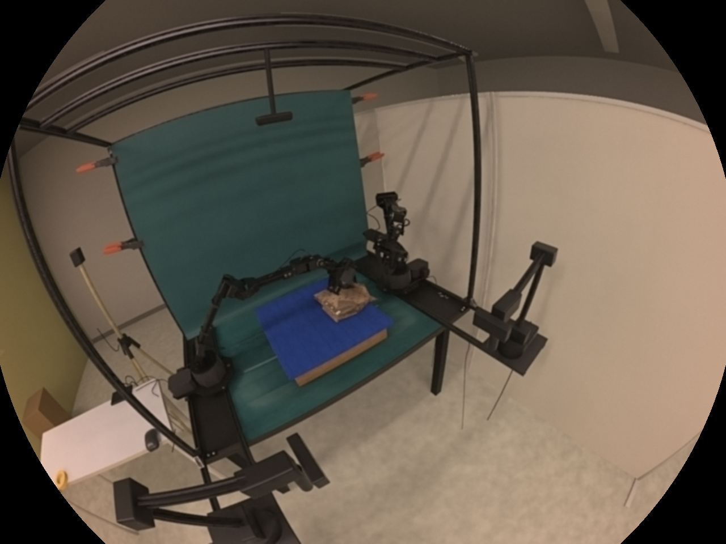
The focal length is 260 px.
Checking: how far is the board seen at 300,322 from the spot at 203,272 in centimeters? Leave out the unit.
54.7
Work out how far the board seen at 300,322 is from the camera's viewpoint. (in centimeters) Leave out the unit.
99.0
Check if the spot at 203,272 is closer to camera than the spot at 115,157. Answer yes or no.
No
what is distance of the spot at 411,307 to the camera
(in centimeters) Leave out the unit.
113.3
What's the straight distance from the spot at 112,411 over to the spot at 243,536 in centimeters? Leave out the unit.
99.3
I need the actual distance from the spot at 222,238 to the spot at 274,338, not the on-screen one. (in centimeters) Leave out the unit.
53.4
